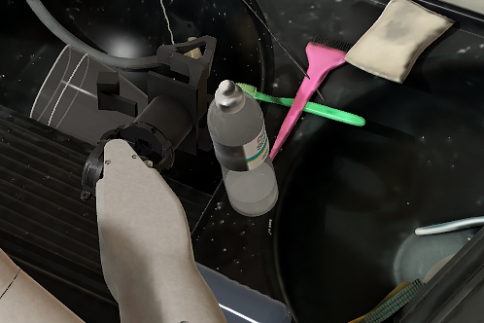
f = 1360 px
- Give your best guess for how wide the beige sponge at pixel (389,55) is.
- 0.07 m
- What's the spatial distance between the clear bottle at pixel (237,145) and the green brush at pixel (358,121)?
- 0.25 m
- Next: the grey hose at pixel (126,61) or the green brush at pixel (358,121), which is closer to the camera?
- the green brush
